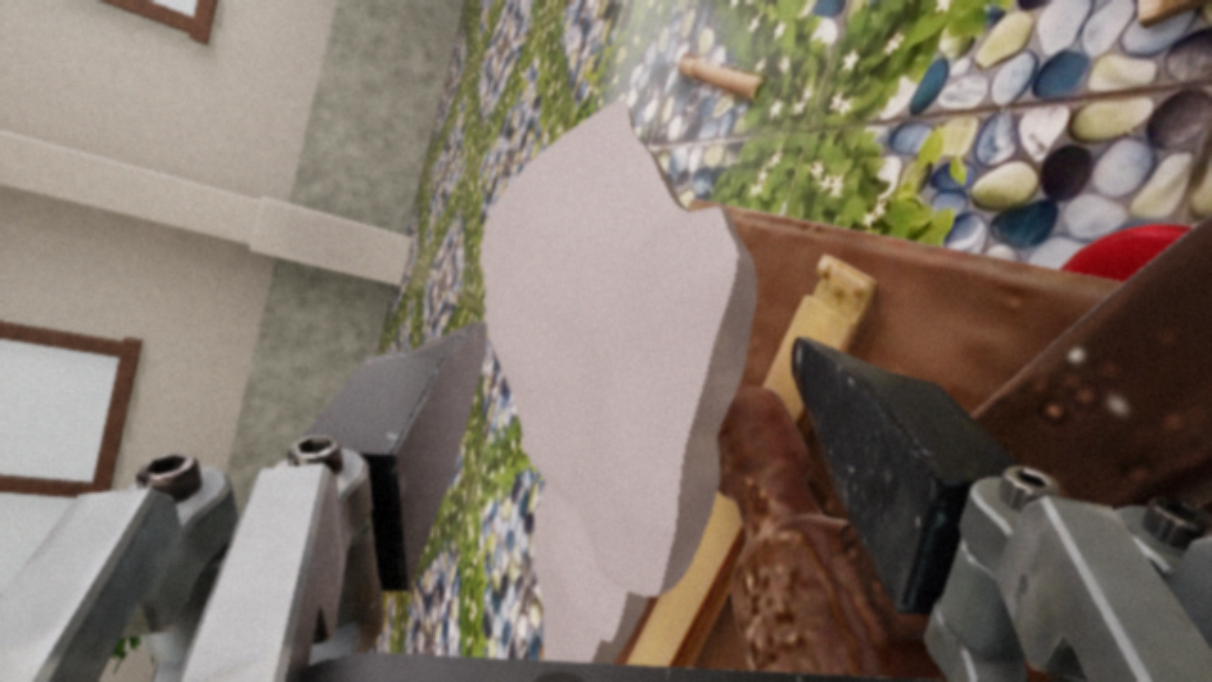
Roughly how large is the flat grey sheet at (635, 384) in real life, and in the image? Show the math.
Real span ≈ 12.2 cm
Edges: (589, 117), (671, 588)
Span in pixels = sqrt((671 - 589)^2 + (588 - 117)^2) = 478 px
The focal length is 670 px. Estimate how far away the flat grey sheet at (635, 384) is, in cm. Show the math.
Distance = focal length * real span / span in pixels = 670 * 12.2 / 478 = 17.1 cm
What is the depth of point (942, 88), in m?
0.648
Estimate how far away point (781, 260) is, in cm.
21.7
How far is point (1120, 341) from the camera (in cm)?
10.7
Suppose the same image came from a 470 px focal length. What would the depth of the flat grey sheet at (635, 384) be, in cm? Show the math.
Distance = focal length * real span / span in pixels = 470 * 12.2 / 478 = 12.0 cm
